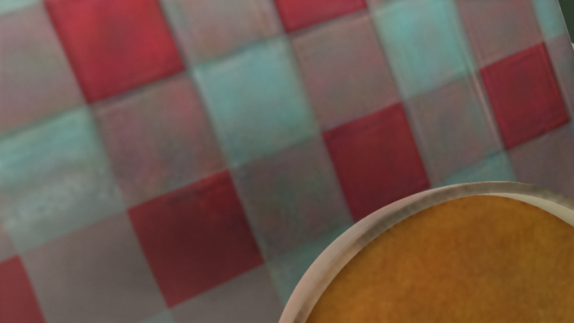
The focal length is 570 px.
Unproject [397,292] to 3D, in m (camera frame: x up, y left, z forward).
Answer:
(-0.033, -0.028, 0.145)

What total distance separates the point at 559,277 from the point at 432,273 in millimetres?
39

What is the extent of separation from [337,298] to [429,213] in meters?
0.032

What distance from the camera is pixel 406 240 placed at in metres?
0.144

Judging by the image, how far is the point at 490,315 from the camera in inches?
5.95

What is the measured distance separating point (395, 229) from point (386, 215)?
0.46 inches

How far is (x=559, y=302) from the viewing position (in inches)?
6.19

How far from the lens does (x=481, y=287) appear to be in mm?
150

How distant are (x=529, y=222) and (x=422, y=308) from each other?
0.038m

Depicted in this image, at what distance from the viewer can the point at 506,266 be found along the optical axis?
0.152 m

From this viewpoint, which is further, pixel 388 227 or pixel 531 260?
pixel 531 260

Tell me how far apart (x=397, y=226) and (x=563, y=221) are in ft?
0.161

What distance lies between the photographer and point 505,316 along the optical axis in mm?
152

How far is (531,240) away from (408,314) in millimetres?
39

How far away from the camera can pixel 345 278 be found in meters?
0.140

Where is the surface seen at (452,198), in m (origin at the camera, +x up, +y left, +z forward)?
(-0.009, -0.040, 0.137)

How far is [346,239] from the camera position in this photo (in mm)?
137

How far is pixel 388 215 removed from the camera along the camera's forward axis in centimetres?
13.3

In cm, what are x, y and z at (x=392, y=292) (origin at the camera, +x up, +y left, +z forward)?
(-3.3, -2.7, 14.4)
